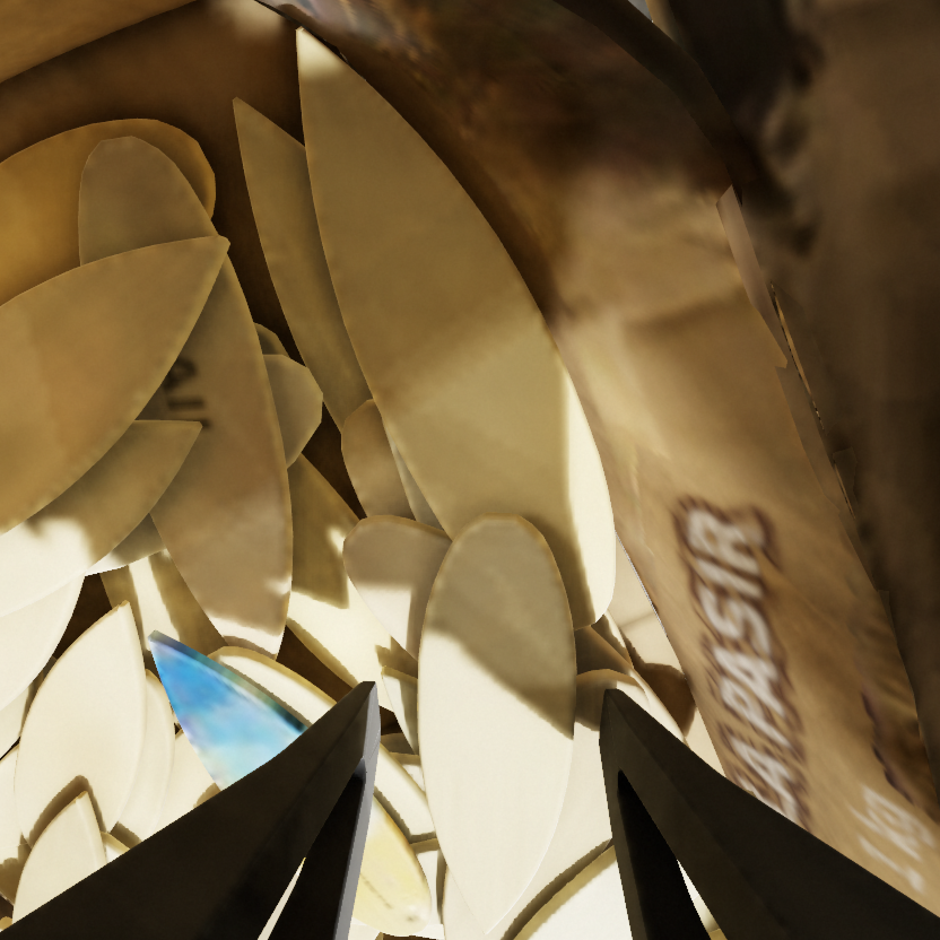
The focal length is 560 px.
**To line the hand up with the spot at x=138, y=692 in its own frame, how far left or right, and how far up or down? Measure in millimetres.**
Left 86 mm / down 15 mm

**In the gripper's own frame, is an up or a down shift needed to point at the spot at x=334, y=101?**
Up

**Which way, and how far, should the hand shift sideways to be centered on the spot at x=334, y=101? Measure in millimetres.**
Left 27 mm

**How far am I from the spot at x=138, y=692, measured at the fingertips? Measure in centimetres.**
9 cm

